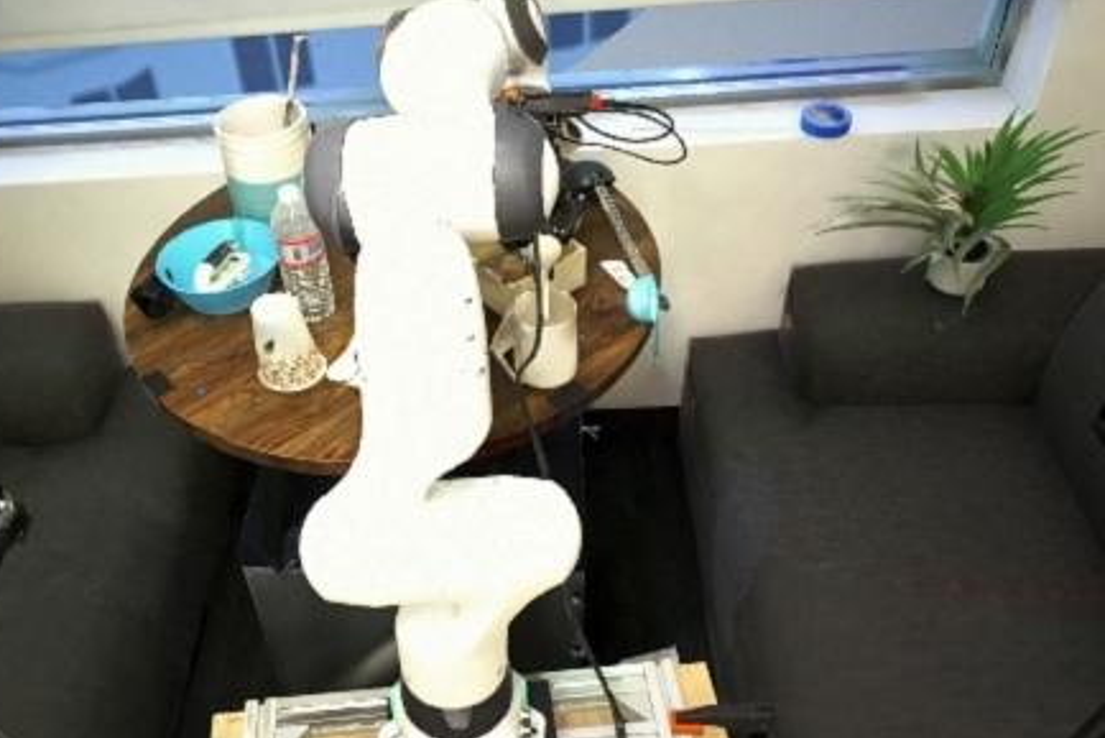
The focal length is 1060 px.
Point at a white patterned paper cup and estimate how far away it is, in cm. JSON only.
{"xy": [279, 366], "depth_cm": 133.3}
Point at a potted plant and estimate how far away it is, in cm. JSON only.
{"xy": [993, 174], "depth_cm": 198.8}
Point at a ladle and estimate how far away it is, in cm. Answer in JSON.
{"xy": [588, 172], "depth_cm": 156.7}
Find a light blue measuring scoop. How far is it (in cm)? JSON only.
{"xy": [639, 300], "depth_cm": 137.0}
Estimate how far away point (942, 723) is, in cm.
164.1
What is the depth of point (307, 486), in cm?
180.4
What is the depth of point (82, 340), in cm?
226.2
